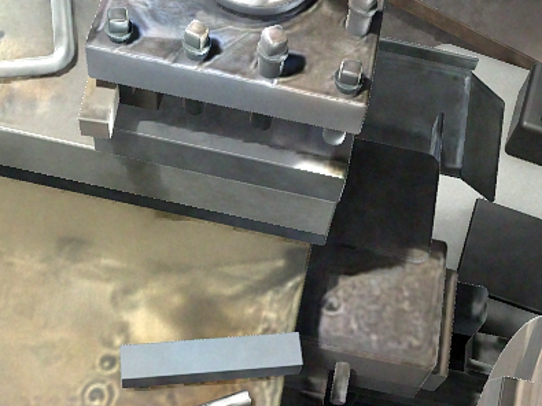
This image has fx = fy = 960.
Q1. How far into the scene is the steel hex key at (33, 69), counting from the camera?
A1. Approx. 56 cm.

Q2. From this vantage point, how far off is the spot at (249, 338)?
A2. Approx. 55 cm.

Q3. distance from camera to the spot at (39, 58)?
A3. Approx. 56 cm.

